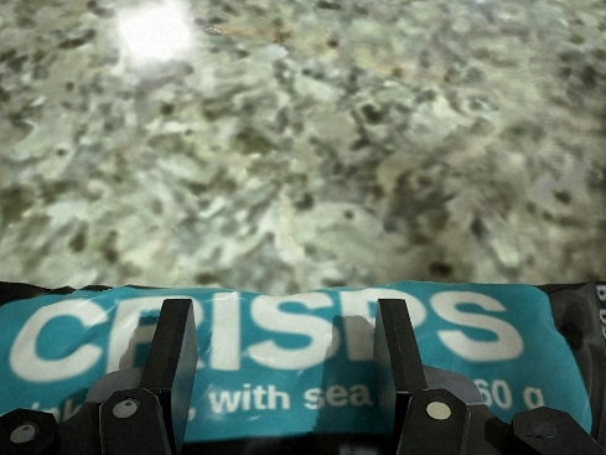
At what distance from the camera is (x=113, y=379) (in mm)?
143

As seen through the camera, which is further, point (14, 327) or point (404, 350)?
point (14, 327)

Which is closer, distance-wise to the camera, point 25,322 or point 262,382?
point 262,382

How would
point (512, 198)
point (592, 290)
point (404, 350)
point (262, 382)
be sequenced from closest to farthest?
1. point (404, 350)
2. point (262, 382)
3. point (592, 290)
4. point (512, 198)

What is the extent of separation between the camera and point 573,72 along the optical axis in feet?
0.957

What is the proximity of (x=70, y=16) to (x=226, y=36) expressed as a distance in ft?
0.253

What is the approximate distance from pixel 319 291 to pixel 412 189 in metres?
0.079

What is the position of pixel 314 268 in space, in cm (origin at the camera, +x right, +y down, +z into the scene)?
(0.4, 1.5, 23.5)

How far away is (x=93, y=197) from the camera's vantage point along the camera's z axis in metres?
0.250

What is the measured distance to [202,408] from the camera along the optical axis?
0.165 m

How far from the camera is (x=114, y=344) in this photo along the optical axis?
0.181 metres

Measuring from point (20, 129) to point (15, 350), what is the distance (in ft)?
0.391

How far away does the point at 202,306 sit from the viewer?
0.622 feet

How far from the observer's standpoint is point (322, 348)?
0.590 feet

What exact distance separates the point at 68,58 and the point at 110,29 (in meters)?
0.026

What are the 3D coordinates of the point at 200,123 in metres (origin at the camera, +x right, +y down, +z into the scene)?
(-0.044, -0.044, 0.272)

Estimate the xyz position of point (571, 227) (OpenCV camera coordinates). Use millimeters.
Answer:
(102, 0, 247)

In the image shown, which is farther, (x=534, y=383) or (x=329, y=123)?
(x=329, y=123)

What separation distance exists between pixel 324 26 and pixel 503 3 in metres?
0.090

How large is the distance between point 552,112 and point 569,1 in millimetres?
76

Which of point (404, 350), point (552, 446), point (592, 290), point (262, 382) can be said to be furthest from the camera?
point (592, 290)

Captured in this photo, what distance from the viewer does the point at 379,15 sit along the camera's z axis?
1.019 ft

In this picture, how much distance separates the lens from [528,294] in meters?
0.207
